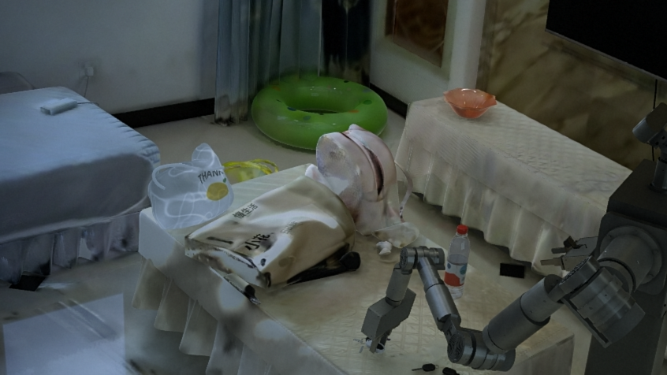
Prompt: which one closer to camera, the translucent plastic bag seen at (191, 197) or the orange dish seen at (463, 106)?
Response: Checking the translucent plastic bag seen at (191, 197) against the orange dish seen at (463, 106), the one with less depth is the translucent plastic bag.

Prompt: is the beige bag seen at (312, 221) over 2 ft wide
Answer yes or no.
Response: no

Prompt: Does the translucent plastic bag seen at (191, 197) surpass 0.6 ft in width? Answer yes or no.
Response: yes

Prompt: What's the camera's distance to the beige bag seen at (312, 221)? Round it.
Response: In this image, the depth of the beige bag seen at (312, 221) is roughly 10 ft.

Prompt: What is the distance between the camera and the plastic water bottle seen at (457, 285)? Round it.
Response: The distance from the camera to the plastic water bottle seen at (457, 285) comes out to 10 ft.

